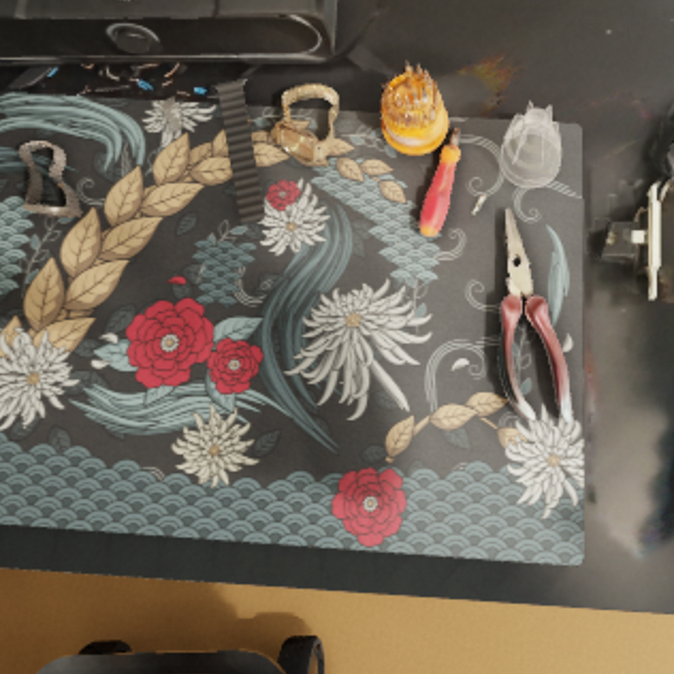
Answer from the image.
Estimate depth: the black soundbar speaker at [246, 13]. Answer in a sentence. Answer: From where the picture was taken, the black soundbar speaker at [246, 13] is about 605 mm away.
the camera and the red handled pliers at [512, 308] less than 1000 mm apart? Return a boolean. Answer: true
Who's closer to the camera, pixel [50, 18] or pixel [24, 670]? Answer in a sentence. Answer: In this photo, of pixel [50, 18] and pixel [24, 670], the one closer to the camera is pixel [50, 18].
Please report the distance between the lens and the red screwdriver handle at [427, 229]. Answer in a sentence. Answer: Looking through the camera, the red screwdriver handle at [427, 229] is about 602 mm away.
